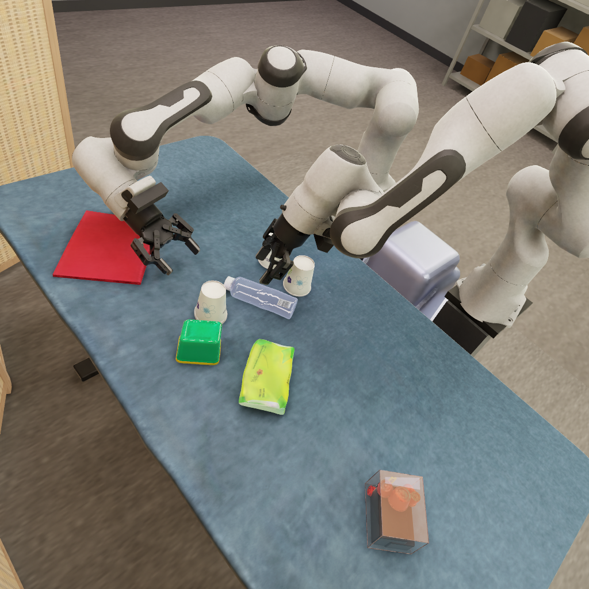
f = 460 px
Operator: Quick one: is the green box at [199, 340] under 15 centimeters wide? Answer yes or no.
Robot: Yes
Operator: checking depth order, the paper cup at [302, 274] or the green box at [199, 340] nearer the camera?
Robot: The green box
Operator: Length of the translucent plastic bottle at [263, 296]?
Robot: 16.0 centimeters
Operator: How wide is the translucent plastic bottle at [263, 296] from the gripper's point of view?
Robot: 5.4 centimeters
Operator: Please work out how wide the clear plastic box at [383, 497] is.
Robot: 11.1 centimeters
